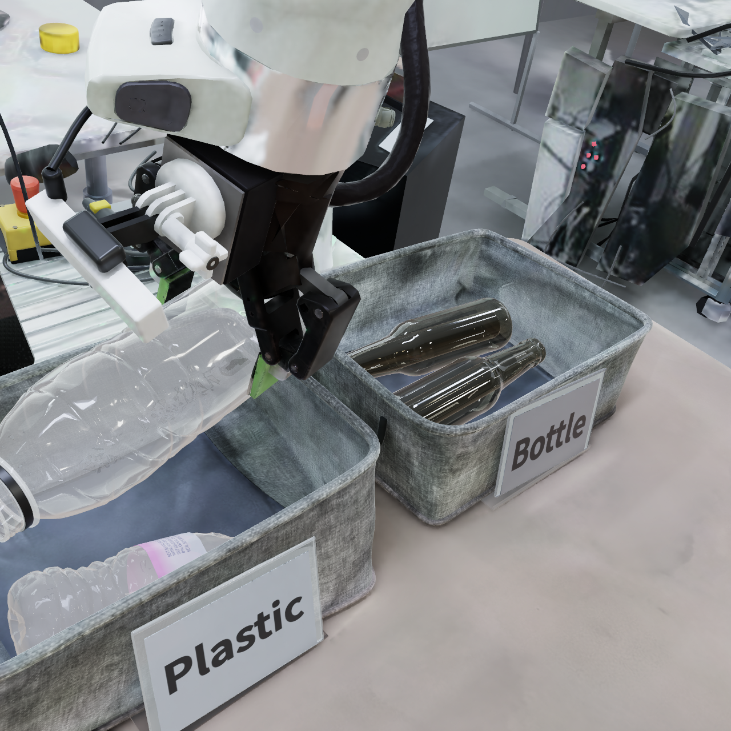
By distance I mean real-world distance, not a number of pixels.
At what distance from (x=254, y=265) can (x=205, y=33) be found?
11.6 centimetres

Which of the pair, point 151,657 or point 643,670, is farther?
point 643,670

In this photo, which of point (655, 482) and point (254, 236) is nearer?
point (254, 236)

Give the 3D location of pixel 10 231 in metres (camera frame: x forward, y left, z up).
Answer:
(1.038, 0.448, 0.170)

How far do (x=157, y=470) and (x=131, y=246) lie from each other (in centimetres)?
51.5

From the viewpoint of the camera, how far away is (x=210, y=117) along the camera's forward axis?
349 millimetres

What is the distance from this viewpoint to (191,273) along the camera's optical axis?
50.7cm

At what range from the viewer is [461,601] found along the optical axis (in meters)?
0.580

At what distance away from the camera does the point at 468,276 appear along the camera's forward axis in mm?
869

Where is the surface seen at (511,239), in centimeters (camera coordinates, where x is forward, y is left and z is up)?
(100.8, -17.9, 15.5)

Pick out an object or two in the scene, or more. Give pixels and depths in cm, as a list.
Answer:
- brown glass bottle (451, 341): 74.8 cm
- yellow cylinder (68, 43): 150.3 cm
- plastic sign (219, 636): 47.6 cm
- bottle sign (547, 429): 65.6 cm

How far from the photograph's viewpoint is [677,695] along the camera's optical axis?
54.6cm

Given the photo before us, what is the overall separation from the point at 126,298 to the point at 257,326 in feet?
0.404

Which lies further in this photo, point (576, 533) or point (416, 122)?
point (576, 533)

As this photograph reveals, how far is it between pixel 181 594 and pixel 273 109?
10.35 inches

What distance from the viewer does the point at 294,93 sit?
338 mm

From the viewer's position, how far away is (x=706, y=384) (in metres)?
0.827

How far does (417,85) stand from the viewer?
0.540 meters
